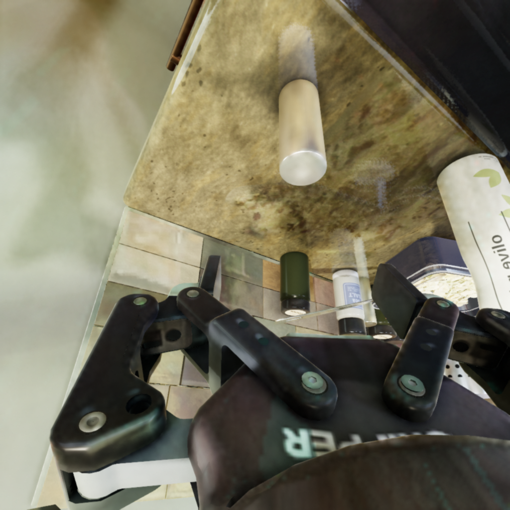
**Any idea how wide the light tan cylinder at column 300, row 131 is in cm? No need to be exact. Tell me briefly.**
The light tan cylinder at column 300, row 131: about 3 cm.

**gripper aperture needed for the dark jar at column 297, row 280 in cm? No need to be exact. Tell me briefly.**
About 4 cm.

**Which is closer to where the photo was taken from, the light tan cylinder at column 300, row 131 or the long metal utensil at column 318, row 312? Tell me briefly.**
The light tan cylinder is nearer the lens.

